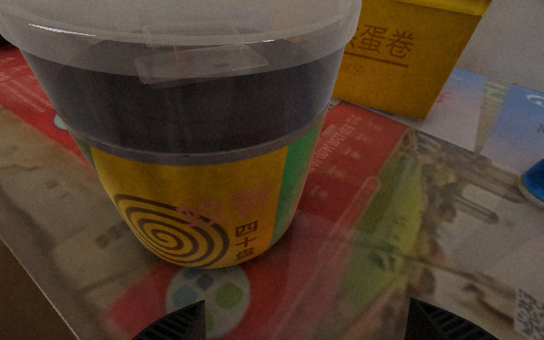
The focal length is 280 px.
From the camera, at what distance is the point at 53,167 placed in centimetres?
21.1

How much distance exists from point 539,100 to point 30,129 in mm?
561

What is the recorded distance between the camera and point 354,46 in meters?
0.271

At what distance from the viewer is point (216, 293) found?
0.154 meters

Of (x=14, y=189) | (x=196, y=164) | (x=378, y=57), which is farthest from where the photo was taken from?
(x=378, y=57)

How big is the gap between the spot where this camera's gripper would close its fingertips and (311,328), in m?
0.041

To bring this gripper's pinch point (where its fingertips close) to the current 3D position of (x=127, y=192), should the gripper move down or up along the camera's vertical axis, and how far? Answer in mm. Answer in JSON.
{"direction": "up", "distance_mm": 48}

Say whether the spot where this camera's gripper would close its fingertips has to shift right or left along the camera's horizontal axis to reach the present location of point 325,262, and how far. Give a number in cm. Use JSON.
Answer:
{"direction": "right", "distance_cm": 2.1}

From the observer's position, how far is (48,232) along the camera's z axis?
17.3 cm

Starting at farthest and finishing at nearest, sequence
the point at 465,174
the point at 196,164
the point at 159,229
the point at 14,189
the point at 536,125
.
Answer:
the point at 536,125
the point at 465,174
the point at 14,189
the point at 159,229
the point at 196,164

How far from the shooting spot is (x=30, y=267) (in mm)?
157

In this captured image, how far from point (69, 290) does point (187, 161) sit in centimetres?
12.0

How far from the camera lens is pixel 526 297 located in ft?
0.544

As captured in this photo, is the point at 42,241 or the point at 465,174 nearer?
the point at 42,241

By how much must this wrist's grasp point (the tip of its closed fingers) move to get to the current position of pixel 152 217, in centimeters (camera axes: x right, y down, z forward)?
(-6.6, -3.6, 0.9)

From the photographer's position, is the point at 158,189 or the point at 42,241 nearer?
the point at 158,189

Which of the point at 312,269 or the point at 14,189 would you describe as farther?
the point at 14,189

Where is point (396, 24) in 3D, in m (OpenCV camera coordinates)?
(0.111, -0.130, 0.246)

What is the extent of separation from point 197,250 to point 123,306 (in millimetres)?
51

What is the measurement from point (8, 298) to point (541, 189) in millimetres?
500

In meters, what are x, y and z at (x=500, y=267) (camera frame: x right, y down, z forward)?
(0.148, 0.063, 0.179)

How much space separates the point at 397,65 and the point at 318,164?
131 millimetres

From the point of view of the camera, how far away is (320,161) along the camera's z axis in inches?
9.40

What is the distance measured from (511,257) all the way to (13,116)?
414 millimetres

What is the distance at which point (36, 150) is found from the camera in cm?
22.2

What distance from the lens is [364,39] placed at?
10.39 inches

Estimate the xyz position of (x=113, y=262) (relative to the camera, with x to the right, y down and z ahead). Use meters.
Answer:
(-0.093, 0.054, 0.163)
